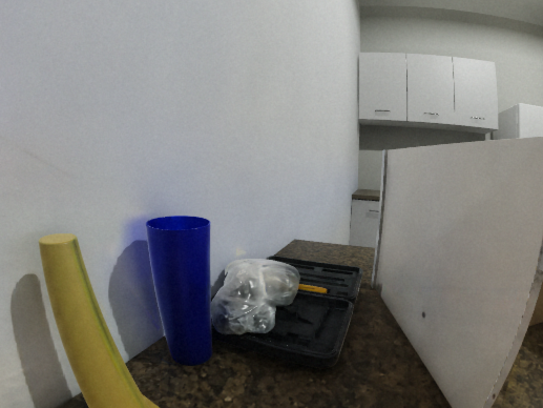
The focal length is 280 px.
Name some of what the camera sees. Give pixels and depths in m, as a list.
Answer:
- blue cup (167, 243): 0.236 m

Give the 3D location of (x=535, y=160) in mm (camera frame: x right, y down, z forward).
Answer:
(168, -27, 124)

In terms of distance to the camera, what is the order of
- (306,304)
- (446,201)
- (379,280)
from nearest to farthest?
(446,201)
(306,304)
(379,280)

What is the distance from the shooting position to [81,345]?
13.9cm

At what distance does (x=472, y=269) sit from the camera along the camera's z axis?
0.640 ft

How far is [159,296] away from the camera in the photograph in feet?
0.833

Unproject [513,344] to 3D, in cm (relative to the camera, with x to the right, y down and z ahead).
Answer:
(16.4, 10.1, 12.9)

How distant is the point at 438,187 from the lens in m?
0.265

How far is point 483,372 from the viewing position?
152mm

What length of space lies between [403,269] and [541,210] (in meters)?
0.244

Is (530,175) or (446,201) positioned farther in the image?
(446,201)

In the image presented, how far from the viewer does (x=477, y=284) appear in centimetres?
18.5

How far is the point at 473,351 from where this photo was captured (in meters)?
0.173

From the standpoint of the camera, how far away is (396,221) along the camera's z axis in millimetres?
388

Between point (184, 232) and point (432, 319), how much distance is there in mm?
266

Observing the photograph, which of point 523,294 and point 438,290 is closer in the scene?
point 523,294

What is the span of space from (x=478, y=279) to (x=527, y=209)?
7.8cm

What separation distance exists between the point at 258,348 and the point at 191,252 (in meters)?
0.137
